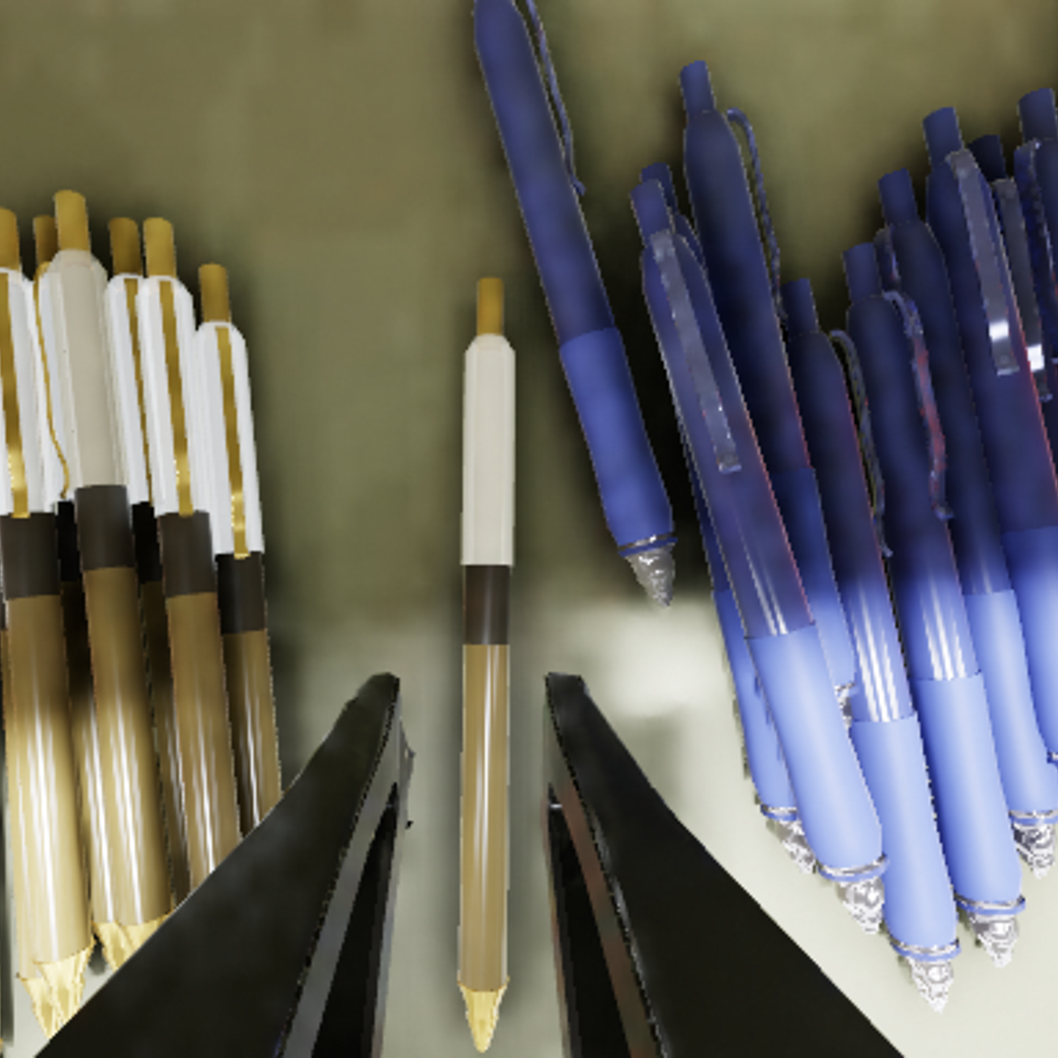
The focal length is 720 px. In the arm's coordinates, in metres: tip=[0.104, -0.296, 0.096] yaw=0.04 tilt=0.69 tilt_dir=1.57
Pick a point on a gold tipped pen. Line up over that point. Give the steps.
Gold tipped pen: at (486, 354)
Where the gripper would land: (466, 679)
Error right in the picture ≈ 0.004 m
Error up in the picture ≈ 0.063 m
Picture right, in the arm's axes = (cos(yaw), sin(yaw)) = (cos(0.04), sin(0.04)) = (0.999, 0.040)
Picture up, in the arm's axes = (-sin(yaw), cos(yaw)) = (-0.040, 0.999)
Move = error right · picture right + error up · picture up = 0.004 · (0.999, 0.040) + 0.063 · (-0.040, 0.999) = (0.001, 0.063) m
Goal = tip + move = (0.104, -0.296) + (0.001, 0.063) = (0.105, -0.233) m
Distance to move = √(0.001² + 0.063²) = 0.063 m
Already lined up (within 0.02 m)? 0.063 ≥ 0.02, so no
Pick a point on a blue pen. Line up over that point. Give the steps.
Blue pen: at (527, 97)
Where the gripper would land: (466, 679)
Error right in the picture ≈ 0.012 m
Error up in the picture ≈ 0.115 m
Picture right, in the arm's axes = (cos(yaw), sin(yaw)) = (cos(0.04), sin(0.04)) = (0.999, 0.040)
Picture up, in the arm's axes = (-sin(yaw), cos(yaw)) = (-0.040, 0.999)
Move = error right · picture right + error up · picture up = 0.012 · (0.999, 0.040) + 0.115 · (-0.040, 0.999) = (0.007, 0.115) m
Goal = tip + move = (0.104, -0.296) + (0.007, 0.115) = (0.111, -0.181) m
Distance to move = √(0.007² + 0.115²) = 0.115 m
Already lined up (within 0.02 m)? 0.115 ≥ 0.02, so no
